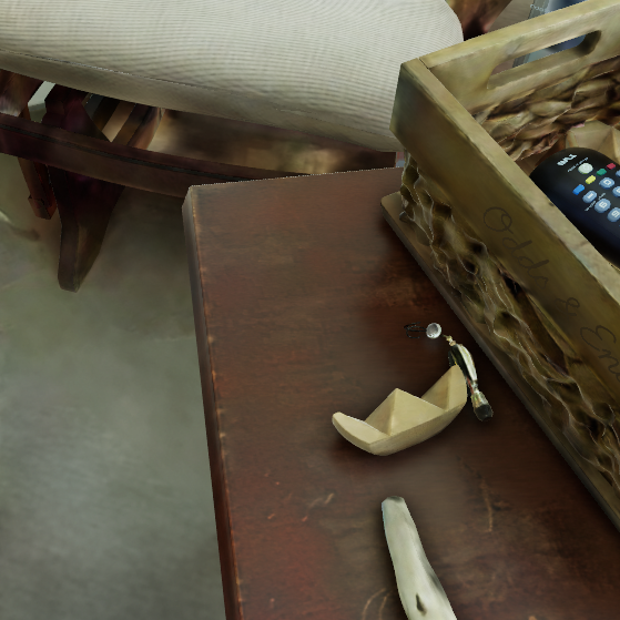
Depth-wise, which is further back, the surface at 148,193 or the metal fishing spinner at 434,329?
Answer: In this photo, of the surface at 148,193 and the metal fishing spinner at 434,329, the more distant one is the surface at 148,193.
Tell me how far into the scene the surface at 549,517 sits, measured from the camera. (in inches)
Answer: The range from the camera to the surface at 549,517 is 18.1 inches.
What is the depth value of the pale carved block at 393,432? (in inches)
Answer: From the lens, the pale carved block at 393,432 is about 17.9 inches away.
If I'm looking through this camera, how far away is the surface at 298,26? (in inches)
Answer: The surface at 298,26 has a depth from the camera of 31.6 inches.
What's the z-distance of the surface at 211,520 from the camera? (in inches)
Answer: The camera sees the surface at 211,520 at a depth of 41.2 inches.
Report the depth value at the surface at 522,192. (in inches)
Answer: The surface at 522,192 lies at roughly 16.6 inches from the camera.
Depth estimate for the surface at 296,200, please. (in inches)
Answer: The distance from the camera to the surface at 296,200 is 22.6 inches.
